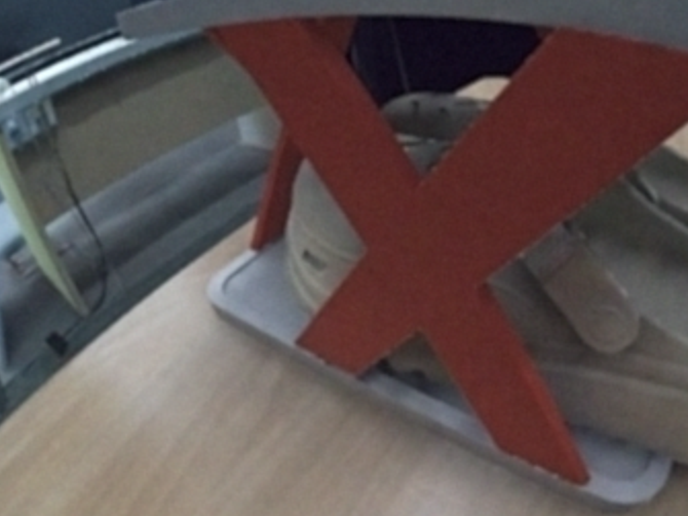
Give the depth of the shoe rack seen at (x=493, y=179) relative to the camera.
about 4.2 in
What depth does the camera see pixel (x=465, y=336) at?
about 5.6 in
Give the depth of pixel (x=500, y=480) relative to the camera.
about 6.5 in
I want to know how far pixel (x=623, y=120) is from the shoe rack seen at (x=493, y=179).
about 1.4 in
Given pixel (x=42, y=512) and pixel (x=220, y=72), return the one farther from the camera.
pixel (x=220, y=72)
How do pixel (x=621, y=414) and pixel (x=623, y=120) compare, which is closer to the camera?
pixel (x=623, y=120)
Give the depth of pixel (x=374, y=159) relative to the camera.
about 5.1 in
What is the Euclidean distance between pixel (x=465, y=336) and pixel (x=220, y=72)?
about 62.5 in
